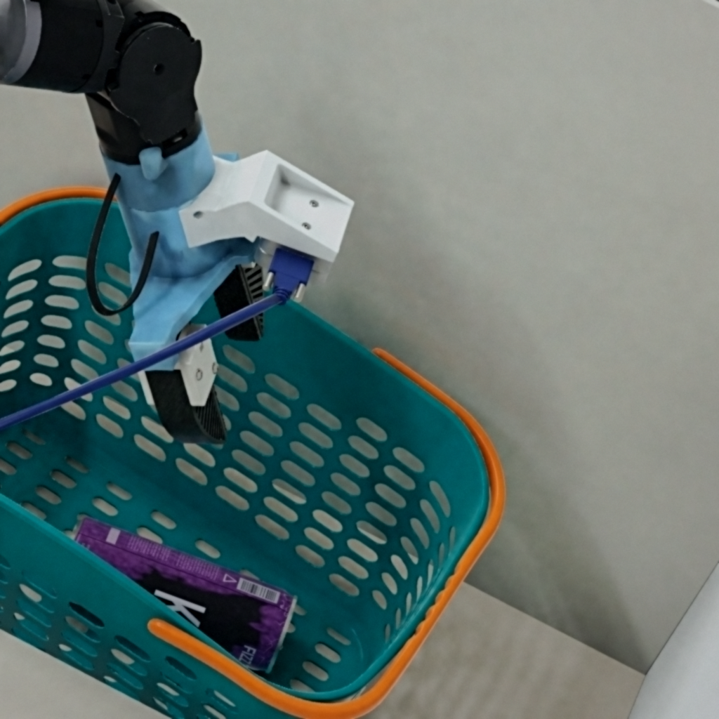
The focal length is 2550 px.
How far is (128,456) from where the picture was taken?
5.767 ft

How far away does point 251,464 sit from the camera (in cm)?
180.2

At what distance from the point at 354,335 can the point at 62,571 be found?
0.943ft

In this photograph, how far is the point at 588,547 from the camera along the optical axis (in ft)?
5.653

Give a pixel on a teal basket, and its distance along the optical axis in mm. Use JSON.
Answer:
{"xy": [317, 344], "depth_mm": 1632}

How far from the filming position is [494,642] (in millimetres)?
1769

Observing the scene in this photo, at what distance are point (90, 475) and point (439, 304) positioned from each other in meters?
0.297

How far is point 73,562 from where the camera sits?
147.7 centimetres

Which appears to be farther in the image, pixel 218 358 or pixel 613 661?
pixel 613 661

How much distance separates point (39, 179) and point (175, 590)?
288 mm

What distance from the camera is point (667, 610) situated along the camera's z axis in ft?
5.688

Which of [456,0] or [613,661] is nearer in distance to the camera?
[456,0]

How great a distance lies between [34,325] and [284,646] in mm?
274

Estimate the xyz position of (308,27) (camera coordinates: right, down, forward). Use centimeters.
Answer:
(-3.0, -19.8, 151.8)

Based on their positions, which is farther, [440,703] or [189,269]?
[440,703]

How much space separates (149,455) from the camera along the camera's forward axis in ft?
5.741

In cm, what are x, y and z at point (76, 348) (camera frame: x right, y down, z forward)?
(-19.2, -0.7, 173.0)

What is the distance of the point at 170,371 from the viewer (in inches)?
55.67
